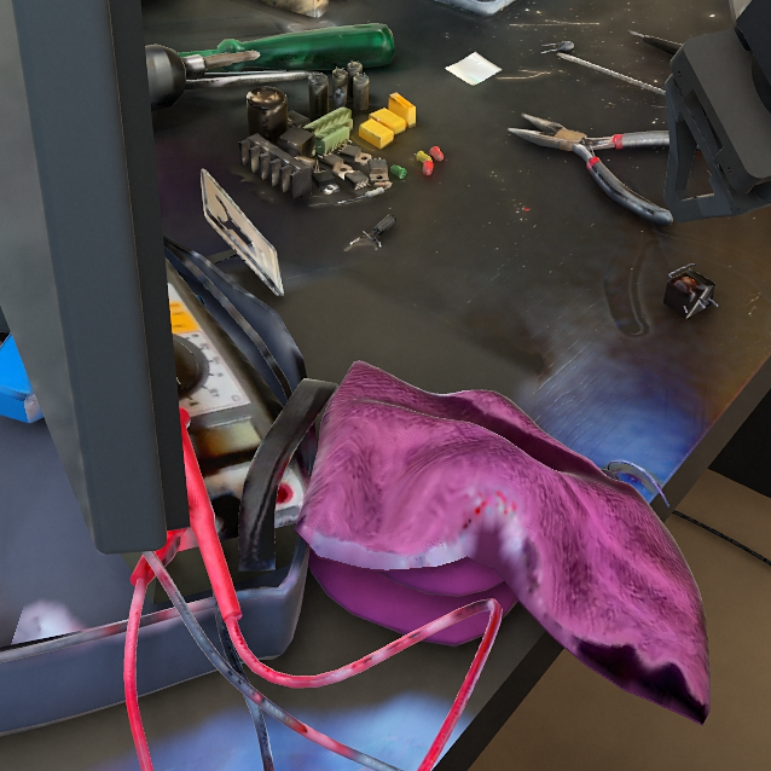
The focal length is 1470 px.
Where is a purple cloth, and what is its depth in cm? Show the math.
Pixel: (390, 549)
Endpoints: (311, 471), (698, 588)
Span in the image = sqrt((698 - 311)^2 + (588 - 471)^2) = 404 px
Physical span ≈ 14.9 cm
Distance from the camera = focal length * physical span / span in the image = 1470 * 14.9 / 404 = 54.2 cm
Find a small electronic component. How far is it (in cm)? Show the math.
Pixel: (680, 289)
Endpoints: (663, 300), (712, 281)
Span in the image = sqrt((712 - 663)^2 + (300 - 281)^2) = 53 px
Physical span ≈ 2.6 cm
Distance from the camera = focal length * physical span / span in the image = 1470 * 2.6 / 53 = 72.1 cm
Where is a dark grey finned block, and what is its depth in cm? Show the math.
Pixel: (253, 156)
Endpoints: (239, 143), (311, 190)
Span in the image = sqrt((311 - 239)^2 + (190 - 143)^2) = 86 px
Physical span ≈ 4.8 cm
Distance from the camera = focal length * physical span / span in the image = 1470 * 4.8 / 86 = 82.0 cm
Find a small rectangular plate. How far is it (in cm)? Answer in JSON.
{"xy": [259, 259], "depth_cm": 71.0}
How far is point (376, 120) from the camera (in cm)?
83.2
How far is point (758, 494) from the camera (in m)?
1.699
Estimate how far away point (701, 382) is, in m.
0.684
